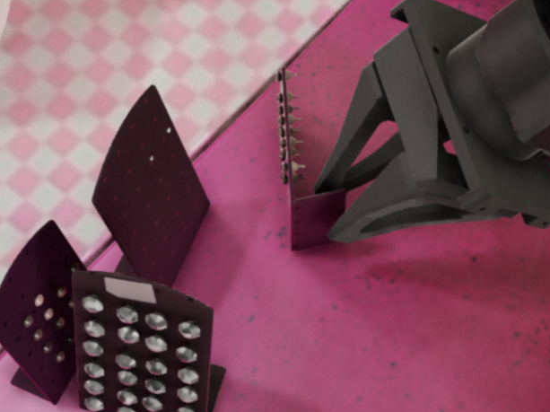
**distance camera pixel <443, 307>**
60.8 centimetres

**Range to the black earring display stand near <309, 232>?**
60.5 centimetres

**Depth estimate for pixel <57, 132>, please.**
65.4 centimetres

